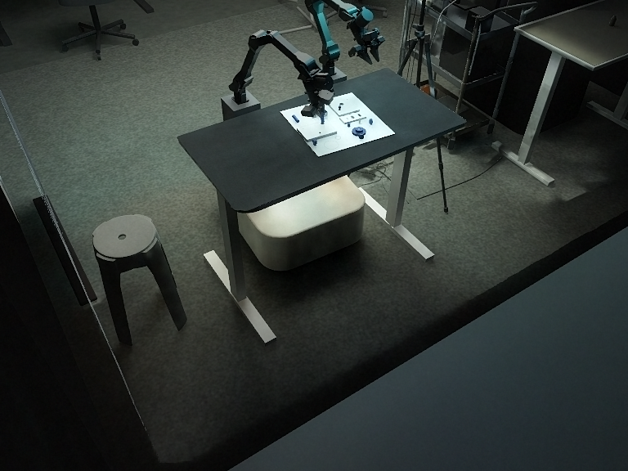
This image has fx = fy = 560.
Operator: Of the white task board seen at 338,130 and the light stand seen at 419,31, which lies nearer to the camera?
Robot: The white task board.
Operator: So how far is the stool seen at 143,238 from the light stand seen at 419,31, in m?
Robot: Roughly 1.7 meters.
Operator: Compute the depth of the table seen at 587,38 in camera coordinates. Give it in m.
Robot: Roughly 3.2 meters.
Operator: Compute the depth of the cart seen at 473,121 in camera coordinates. Give it in m.
Robot: Roughly 3.9 meters.
